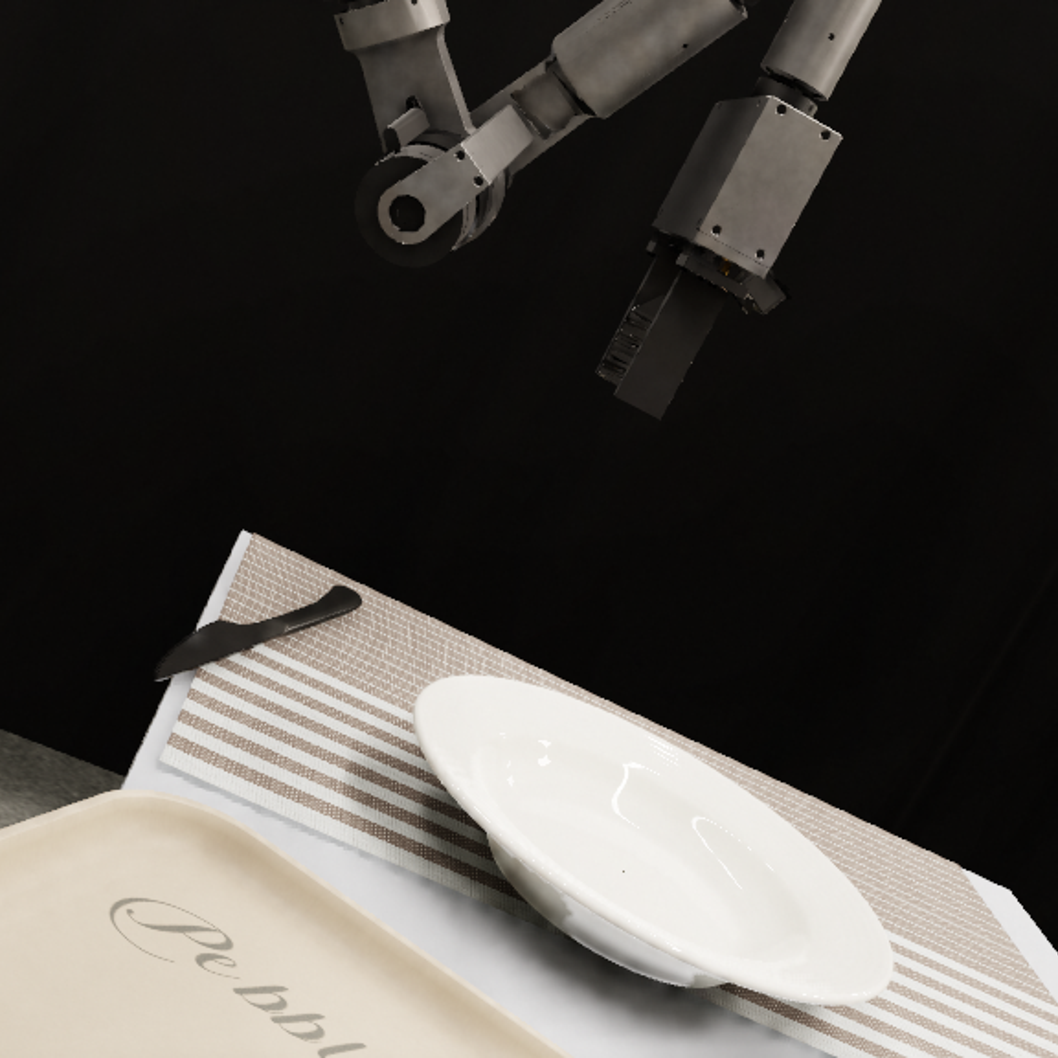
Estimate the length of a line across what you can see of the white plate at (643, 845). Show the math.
True span ≈ 19.5 cm
Edges: (413, 716), (877, 994)
Span in pixels = √((877 − 413)² + (994 − 716)²) = 541 px
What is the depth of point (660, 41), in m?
0.83
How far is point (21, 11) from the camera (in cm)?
148.8
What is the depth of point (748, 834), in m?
0.66
